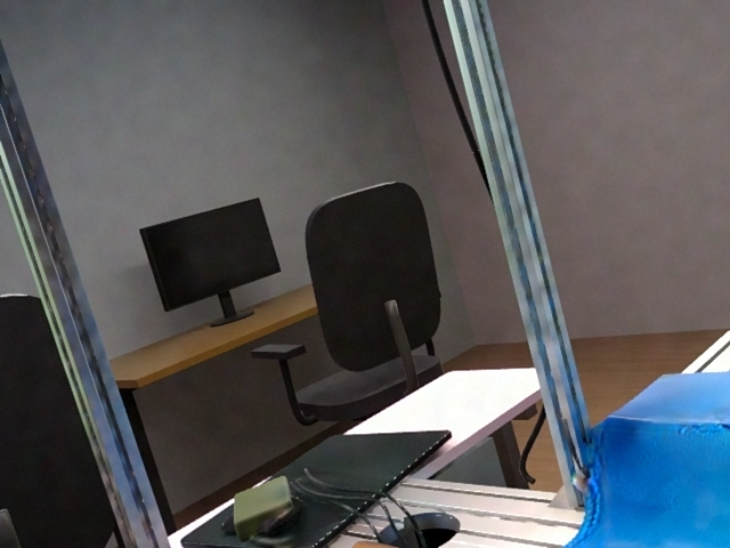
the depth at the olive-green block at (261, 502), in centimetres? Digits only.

99.0

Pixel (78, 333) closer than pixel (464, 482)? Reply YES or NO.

YES

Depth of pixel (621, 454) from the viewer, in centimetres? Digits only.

78.6

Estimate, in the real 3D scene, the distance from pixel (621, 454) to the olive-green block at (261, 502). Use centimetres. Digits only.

44.6

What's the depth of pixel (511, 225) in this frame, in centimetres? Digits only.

79.7

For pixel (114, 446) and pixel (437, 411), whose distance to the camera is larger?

pixel (437, 411)

